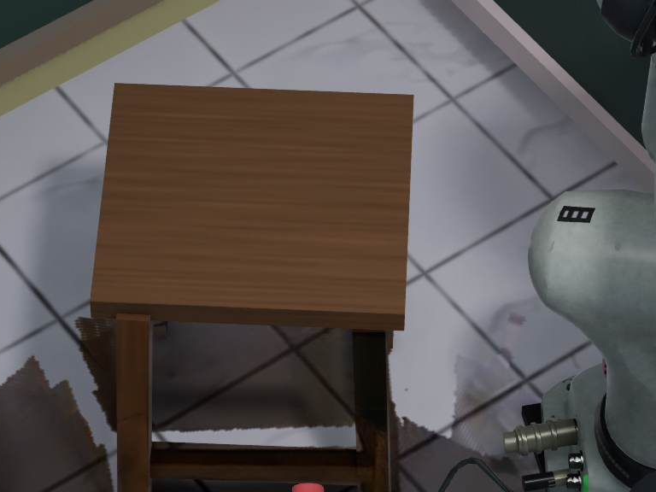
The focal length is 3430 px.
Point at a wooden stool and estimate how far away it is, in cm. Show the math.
Position in the image: (271, 186)
Edge pixels: (240, 480), (256, 89)
Apparent size = √((256 − 240)² + (480 − 89)²) = 391 px
True size ≈ 33.3 cm
Depth = focal length × true size ÷ apparent size = 3430 × 33.3 ÷ 391 = 292.1 cm
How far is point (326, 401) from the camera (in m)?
3.031
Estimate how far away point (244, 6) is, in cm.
332.3
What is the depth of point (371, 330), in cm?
274.9
